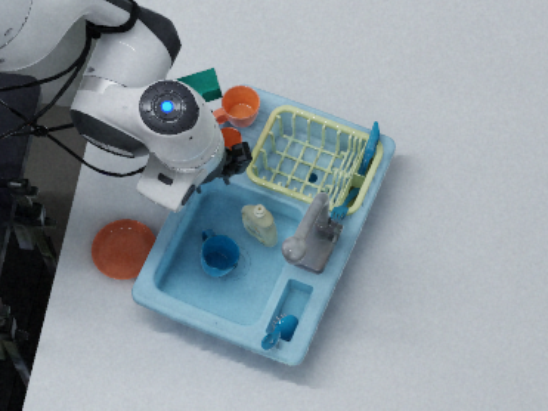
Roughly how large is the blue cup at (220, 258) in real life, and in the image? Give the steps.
Actual size ≈ 6.5 cm
Edge pixels: (220, 233), (220, 276)
Size in the image = 276 - 233 = 43 px
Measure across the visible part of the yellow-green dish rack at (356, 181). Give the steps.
Actual size ≈ 18.4 cm
Edge pixels: (258, 139), (372, 181)
Size in the image = √((372 - 258)² + (181 - 139)²) = 121 px
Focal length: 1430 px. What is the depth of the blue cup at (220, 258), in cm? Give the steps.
Distance from the camera = focal length · actual size / size in the image = 1430 · 6.5 / 43 = 216.2 cm
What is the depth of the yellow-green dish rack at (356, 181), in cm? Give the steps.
Distance from the camera = focal length · actual size / size in the image = 1430 · 18.4 / 121 = 217.5 cm
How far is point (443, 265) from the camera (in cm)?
219.0
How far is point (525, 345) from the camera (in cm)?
213.6
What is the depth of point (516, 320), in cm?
215.4
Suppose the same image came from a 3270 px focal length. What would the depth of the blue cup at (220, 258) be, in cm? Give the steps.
Distance from the camera = focal length · actual size / size in the image = 3270 · 6.5 / 43 = 494.3 cm
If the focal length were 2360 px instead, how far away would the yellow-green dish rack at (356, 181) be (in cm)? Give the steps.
Distance from the camera = focal length · actual size / size in the image = 2360 · 18.4 / 121 = 358.9 cm
